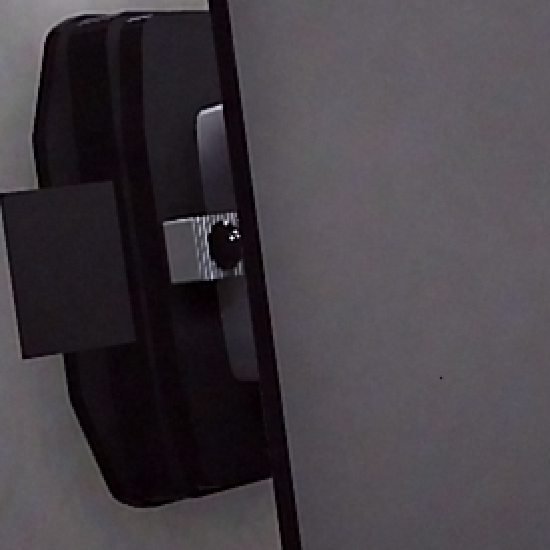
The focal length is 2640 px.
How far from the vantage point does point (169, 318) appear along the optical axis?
9.020 feet

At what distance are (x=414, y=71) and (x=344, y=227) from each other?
127mm

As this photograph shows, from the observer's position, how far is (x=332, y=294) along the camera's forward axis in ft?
6.31

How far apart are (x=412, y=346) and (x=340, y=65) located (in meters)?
0.21

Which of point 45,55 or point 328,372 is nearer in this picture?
point 328,372

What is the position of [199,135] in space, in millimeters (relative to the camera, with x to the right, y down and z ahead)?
(-80, -149, 2817)

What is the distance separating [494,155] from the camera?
184.0cm

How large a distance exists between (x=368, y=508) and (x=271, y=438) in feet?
0.31

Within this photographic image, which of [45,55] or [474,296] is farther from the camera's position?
[45,55]

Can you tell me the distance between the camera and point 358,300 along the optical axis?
1.91 meters

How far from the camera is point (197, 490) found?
2800mm

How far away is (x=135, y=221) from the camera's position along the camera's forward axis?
9.068ft

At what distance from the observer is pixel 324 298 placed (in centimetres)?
192.7

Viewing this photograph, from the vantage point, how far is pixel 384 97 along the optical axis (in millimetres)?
1888

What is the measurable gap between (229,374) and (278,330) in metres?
0.87

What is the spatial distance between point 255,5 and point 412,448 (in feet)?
1.14

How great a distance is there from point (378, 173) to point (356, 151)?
2.4 centimetres

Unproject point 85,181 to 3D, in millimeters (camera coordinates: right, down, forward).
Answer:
(-200, -98, 2785)

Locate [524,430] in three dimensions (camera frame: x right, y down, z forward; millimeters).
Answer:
(174, 108, 1839)

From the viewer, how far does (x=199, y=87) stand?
2833 mm
